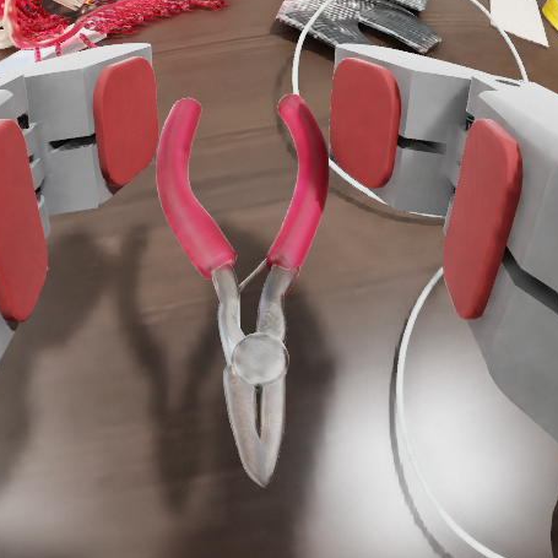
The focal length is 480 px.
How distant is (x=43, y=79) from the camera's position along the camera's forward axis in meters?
0.087

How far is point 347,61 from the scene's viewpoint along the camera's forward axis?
11.3cm

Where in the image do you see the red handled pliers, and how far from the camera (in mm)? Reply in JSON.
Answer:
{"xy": [249, 364], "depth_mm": 105}

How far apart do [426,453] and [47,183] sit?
0.154 metres

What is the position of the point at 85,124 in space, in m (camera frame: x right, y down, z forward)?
(-0.043, -0.034, 0.096)

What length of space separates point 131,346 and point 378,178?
117 millimetres

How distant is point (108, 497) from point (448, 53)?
1.052 ft

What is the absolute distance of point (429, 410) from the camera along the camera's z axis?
17.3cm

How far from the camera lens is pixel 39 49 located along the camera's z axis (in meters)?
0.259

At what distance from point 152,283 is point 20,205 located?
0.126 metres

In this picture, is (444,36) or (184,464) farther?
(444,36)

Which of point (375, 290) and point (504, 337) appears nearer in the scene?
point (504, 337)

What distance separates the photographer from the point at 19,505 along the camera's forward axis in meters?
0.145

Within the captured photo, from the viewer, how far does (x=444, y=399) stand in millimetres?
176

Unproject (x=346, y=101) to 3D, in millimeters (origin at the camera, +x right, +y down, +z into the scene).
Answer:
(18, -46, 119)

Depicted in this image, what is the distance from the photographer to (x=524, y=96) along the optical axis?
75mm

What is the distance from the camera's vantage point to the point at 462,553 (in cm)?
14.7

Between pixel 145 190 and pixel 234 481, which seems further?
pixel 145 190
